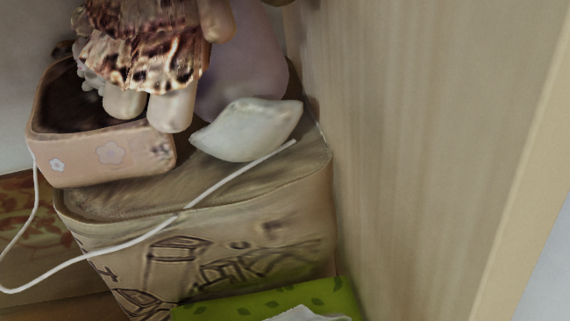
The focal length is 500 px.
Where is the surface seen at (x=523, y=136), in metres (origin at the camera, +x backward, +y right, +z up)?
(-0.116, 0.053, 0.006)

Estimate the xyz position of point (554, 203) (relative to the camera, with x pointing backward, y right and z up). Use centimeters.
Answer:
(-13.6, 6.9, -1.1)

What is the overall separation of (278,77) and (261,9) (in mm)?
52

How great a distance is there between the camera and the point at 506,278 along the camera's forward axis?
0.161 metres

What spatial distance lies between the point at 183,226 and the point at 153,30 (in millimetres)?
137

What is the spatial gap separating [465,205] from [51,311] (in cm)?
45.5

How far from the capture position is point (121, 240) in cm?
34.3

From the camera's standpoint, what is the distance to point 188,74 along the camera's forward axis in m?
0.276

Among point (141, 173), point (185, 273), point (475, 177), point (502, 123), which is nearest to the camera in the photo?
point (502, 123)

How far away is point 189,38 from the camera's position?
0.277 m

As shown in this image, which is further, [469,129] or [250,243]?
[250,243]

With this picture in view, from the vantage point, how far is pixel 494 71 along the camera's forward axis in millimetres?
121

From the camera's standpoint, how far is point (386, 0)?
178mm

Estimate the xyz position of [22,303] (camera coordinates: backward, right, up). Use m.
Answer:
(-0.495, -0.263, -0.143)

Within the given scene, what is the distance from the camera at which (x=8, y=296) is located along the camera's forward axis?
1.646 feet

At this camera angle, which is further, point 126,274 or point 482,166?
point 126,274

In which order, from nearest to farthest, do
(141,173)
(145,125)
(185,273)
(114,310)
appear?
(145,125), (141,173), (185,273), (114,310)

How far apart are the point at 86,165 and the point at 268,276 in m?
0.174

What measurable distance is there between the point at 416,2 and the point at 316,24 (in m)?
0.154

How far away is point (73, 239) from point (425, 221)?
453mm

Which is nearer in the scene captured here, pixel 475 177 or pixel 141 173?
pixel 475 177

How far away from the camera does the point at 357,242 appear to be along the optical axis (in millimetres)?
347

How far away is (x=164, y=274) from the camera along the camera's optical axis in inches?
15.27
